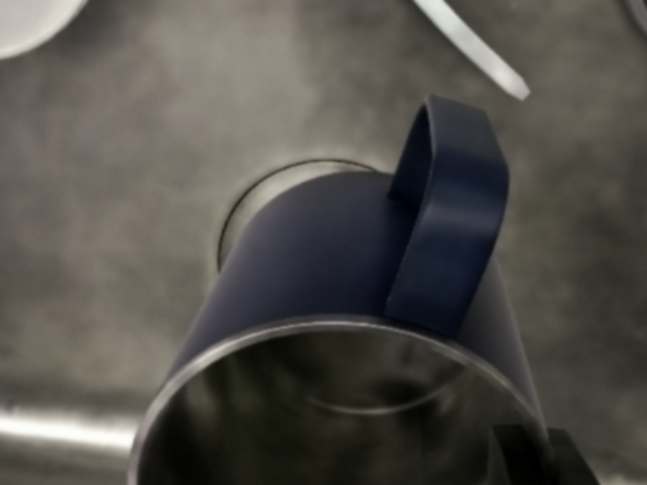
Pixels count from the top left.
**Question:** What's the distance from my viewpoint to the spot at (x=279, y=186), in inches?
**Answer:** 14.6 in

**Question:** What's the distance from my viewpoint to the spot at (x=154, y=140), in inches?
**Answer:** 14.3 in

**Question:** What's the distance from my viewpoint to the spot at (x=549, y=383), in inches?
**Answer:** 15.4 in

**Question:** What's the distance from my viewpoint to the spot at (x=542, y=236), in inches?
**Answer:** 14.3 in

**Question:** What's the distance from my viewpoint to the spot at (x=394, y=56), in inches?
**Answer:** 13.4 in

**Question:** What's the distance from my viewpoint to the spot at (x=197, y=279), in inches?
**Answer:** 15.3 in

